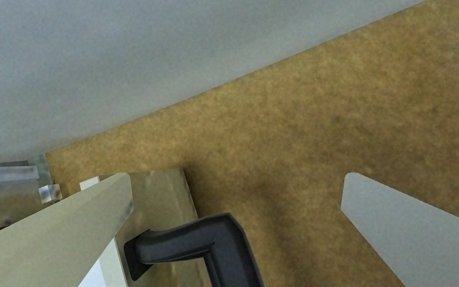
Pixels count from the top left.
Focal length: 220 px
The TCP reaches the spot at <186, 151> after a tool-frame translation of 68mm to the left, 54mm down and 243mm forward.
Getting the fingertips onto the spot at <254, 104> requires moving 34mm to the right, 15mm up and 251mm forward.
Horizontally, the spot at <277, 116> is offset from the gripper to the right.
